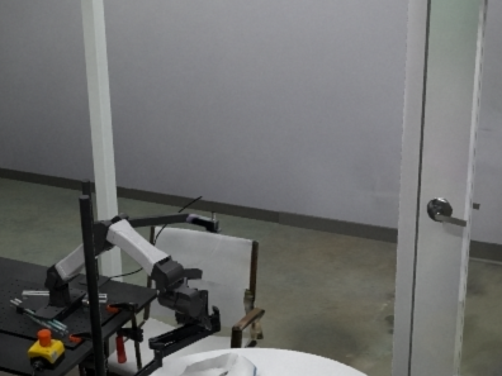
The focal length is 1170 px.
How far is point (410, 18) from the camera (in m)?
3.71
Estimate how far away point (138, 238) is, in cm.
323.9
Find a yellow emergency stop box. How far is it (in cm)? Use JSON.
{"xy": [38, 353], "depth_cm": 331.2}
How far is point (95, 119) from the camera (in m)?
4.42
